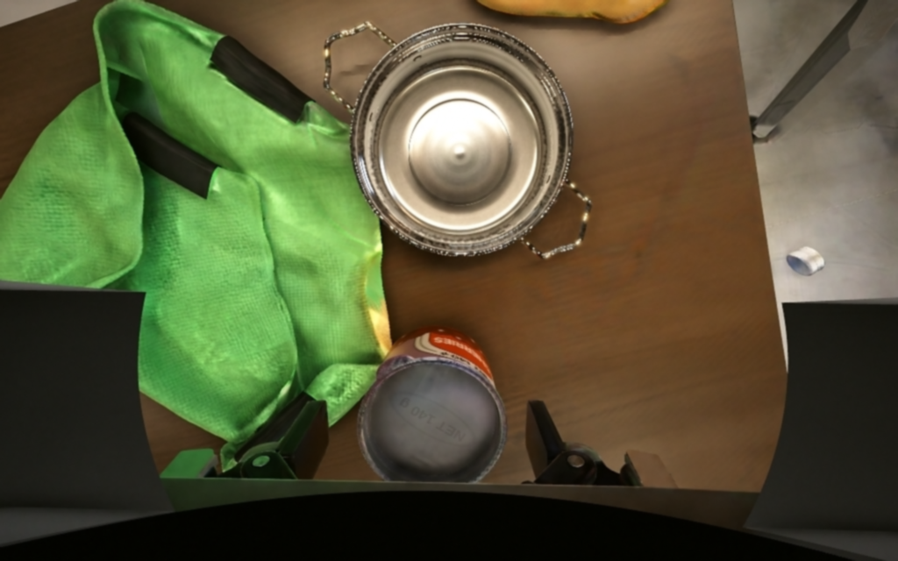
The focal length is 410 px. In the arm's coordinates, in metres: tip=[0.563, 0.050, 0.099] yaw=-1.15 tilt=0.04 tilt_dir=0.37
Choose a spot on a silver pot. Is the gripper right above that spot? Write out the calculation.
Silver pot: at (454, 142)
Where the gripper would land: (431, 368)
Error right in the picture ≈ 0.013 m
Error up in the picture ≈ 0.122 m
Picture right, in the arm's axes = (cos(yaw), sin(yaw)) = (cos(-1.15), sin(-1.15)) = (0.408, -0.913)
Picture up, in the arm's axes = (-sin(yaw), cos(yaw)) = (0.913, 0.408)
Move = error right · picture right + error up · picture up = 0.013 · (0.408, -0.913) + 0.122 · (0.913, 0.408) = (0.117, 0.038) m
Goal = tip + move = (0.563, 0.050) + (0.117, 0.038) = (0.680, 0.088) m
Length of the move = √(0.117² + 0.038²) = 0.123 m
Lined up (within 0.02 m)? 0.123 ≥ 0.02, so no
